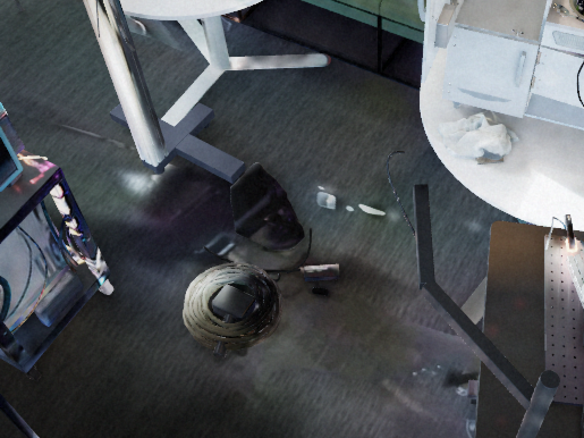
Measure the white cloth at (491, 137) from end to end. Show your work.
Physical size ≈ 22.6 cm
Endpoints: (443, 137), (518, 137)
Size in the image = 518 - 443 = 75 px
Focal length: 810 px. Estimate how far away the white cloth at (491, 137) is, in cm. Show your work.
Distance from the camera = focal length × physical size / size in the image = 810 × 22.6 / 75 = 244.1 cm
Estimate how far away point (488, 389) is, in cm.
186.2
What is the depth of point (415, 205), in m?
1.632
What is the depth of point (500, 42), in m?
2.239
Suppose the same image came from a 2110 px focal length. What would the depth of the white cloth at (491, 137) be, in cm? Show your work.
Distance from the camera = focal length × physical size / size in the image = 2110 × 22.6 / 75 = 635.8 cm
